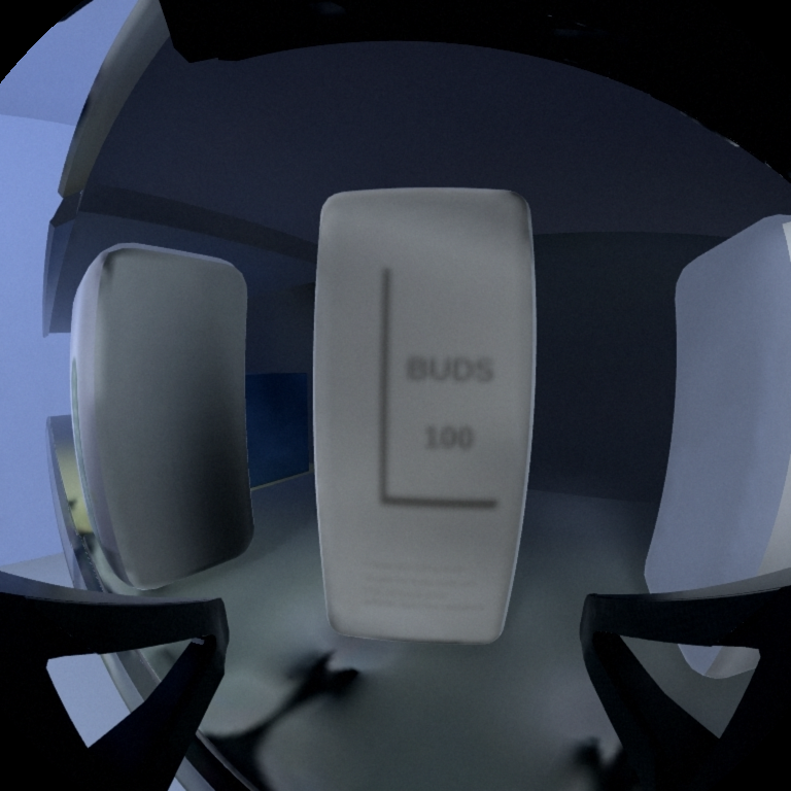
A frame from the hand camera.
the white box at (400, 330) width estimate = 6.8 cm.
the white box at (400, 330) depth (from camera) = 10.1 cm.
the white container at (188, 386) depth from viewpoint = 13.1 cm.
